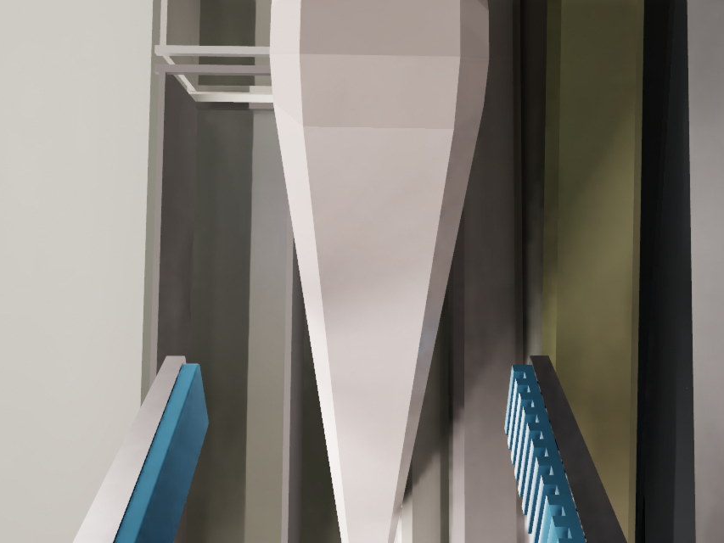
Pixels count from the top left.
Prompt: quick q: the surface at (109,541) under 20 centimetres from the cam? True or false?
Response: true

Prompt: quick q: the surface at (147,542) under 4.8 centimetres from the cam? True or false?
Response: false

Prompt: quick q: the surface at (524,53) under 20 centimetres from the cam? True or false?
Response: false

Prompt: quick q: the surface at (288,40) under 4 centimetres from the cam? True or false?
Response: false

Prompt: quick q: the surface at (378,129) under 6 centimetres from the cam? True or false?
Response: false

